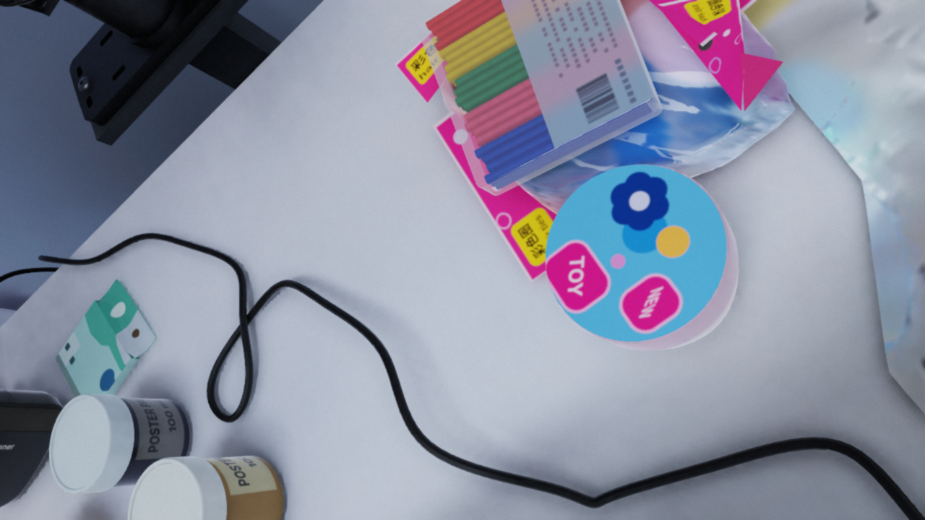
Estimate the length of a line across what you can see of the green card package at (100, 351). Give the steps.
Physical span: about 7.4 cm
Edges: (72, 390), (135, 305)
Apparent span = sqrt((135 - 72)^2 + (390 - 305)^2) = 106 px
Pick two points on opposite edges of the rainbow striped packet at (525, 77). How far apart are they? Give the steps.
Physical span: about 8.0 cm
Edges: (447, 108), (633, 35)
Apparent span = sqrt((633 - 447)^2 + (108 - 35)^2) = 200 px
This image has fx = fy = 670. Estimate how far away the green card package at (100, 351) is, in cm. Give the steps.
Distance = focal length * physical span / apparent span = 670 * 7.4 / 106 = 46.8 cm
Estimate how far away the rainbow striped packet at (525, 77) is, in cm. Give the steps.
Distance = focal length * physical span / apparent span = 670 * 8.0 / 200 = 26.8 cm
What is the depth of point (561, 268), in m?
0.249
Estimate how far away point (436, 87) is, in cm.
32.5
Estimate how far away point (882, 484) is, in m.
0.226
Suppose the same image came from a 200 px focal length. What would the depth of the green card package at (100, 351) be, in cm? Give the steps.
Distance = focal length * physical span / apparent span = 200 * 7.4 / 106 = 14.0 cm
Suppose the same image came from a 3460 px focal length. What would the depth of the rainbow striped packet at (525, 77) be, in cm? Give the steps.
Distance = focal length * physical span / apparent span = 3460 * 8.0 / 200 = 138.4 cm
